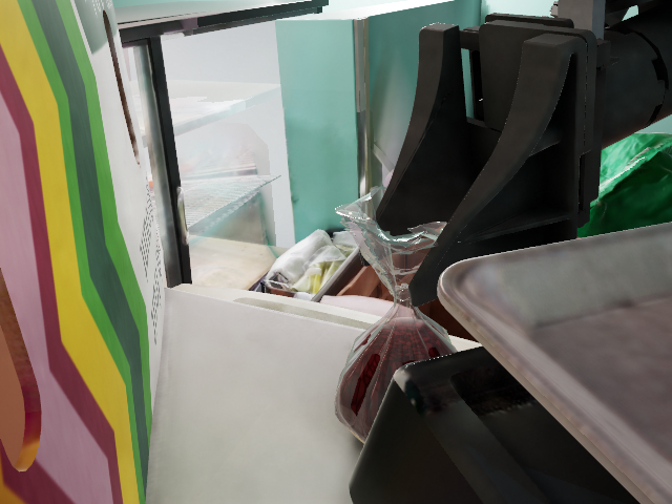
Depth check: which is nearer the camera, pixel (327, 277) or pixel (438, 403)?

pixel (438, 403)

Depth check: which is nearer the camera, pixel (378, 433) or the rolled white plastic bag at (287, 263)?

pixel (378, 433)

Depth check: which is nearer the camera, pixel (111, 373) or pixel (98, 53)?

pixel (111, 373)

